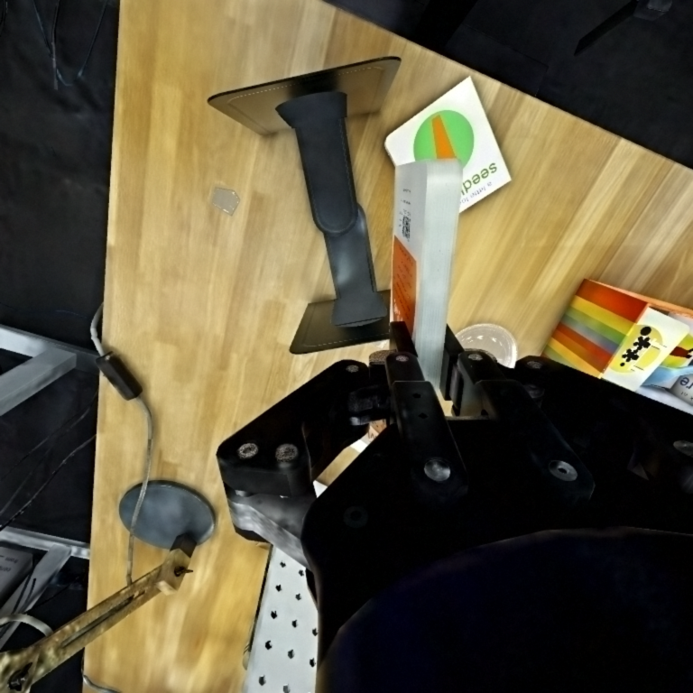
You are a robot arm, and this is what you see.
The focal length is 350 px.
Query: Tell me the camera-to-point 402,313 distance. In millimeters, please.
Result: 173 mm
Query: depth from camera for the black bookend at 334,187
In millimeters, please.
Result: 355 mm
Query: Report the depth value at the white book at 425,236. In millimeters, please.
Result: 123 mm
